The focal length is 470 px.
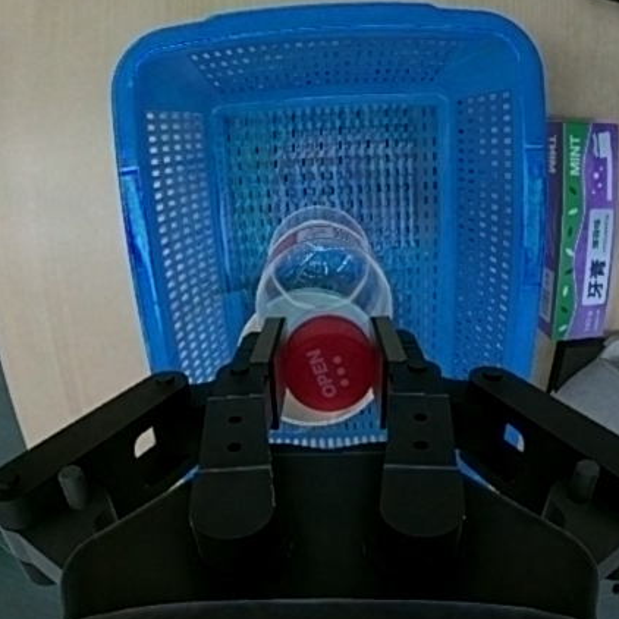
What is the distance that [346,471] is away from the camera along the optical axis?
81mm

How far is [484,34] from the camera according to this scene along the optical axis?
0.772 ft

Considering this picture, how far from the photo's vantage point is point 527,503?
9.2cm

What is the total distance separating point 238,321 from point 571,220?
0.298m

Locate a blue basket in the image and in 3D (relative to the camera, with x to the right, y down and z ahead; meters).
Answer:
[181, 85], at (-0.093, -0.158, 0.300)

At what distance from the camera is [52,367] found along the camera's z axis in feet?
1.469

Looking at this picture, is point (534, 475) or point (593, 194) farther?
point (593, 194)

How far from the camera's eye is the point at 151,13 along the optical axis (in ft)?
1.069

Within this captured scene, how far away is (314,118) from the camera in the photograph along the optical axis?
0.351 meters

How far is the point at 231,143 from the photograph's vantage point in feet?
1.182

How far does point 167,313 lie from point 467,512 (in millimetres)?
273

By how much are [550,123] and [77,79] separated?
0.411m

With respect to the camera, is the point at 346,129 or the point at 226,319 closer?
the point at 346,129

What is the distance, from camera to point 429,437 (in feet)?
0.259

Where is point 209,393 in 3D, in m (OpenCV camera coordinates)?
(-0.026, 0.021, 0.116)

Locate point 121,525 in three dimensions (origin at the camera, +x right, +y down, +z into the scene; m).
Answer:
(-0.031, 0.035, 0.067)

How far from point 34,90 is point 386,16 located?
0.324 m

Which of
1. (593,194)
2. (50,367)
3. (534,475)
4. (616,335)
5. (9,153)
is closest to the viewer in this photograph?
(534,475)
